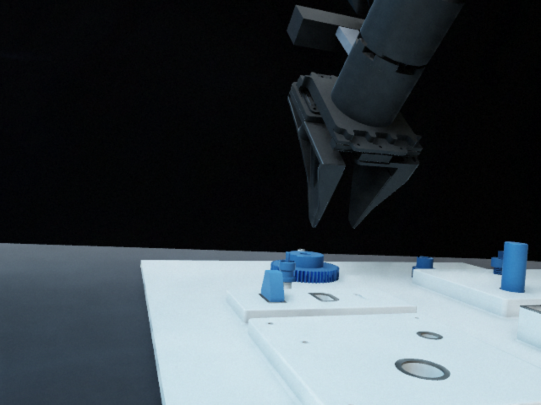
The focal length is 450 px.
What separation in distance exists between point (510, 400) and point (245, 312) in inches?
5.51

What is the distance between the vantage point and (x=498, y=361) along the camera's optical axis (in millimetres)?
202

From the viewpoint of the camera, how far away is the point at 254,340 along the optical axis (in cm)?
22.9

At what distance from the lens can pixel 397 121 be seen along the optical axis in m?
0.379

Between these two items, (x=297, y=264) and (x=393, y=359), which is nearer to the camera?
(x=393, y=359)

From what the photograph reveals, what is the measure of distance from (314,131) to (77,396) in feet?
0.866

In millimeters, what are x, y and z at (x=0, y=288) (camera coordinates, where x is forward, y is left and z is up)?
(332, 198, -63)

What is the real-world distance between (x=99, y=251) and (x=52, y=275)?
138mm

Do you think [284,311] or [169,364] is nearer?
[169,364]

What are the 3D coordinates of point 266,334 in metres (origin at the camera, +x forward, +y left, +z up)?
(0.219, 0.002, -0.064)

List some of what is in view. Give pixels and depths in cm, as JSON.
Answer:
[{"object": "blue upright block", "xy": [272, 279], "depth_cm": 28.4}, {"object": "blue cylindrical connector", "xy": [289, 268], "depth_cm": 33.5}, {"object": "blue peg", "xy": [512, 272], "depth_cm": 33.3}]

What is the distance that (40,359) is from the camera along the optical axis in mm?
211

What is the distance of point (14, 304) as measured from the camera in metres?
0.295

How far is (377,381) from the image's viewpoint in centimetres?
17.3

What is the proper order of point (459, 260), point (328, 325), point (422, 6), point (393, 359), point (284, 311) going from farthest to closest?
1. point (459, 260)
2. point (422, 6)
3. point (284, 311)
4. point (328, 325)
5. point (393, 359)

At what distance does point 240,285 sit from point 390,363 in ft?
0.603

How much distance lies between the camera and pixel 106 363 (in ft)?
0.693

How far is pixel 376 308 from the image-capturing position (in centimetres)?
28.6
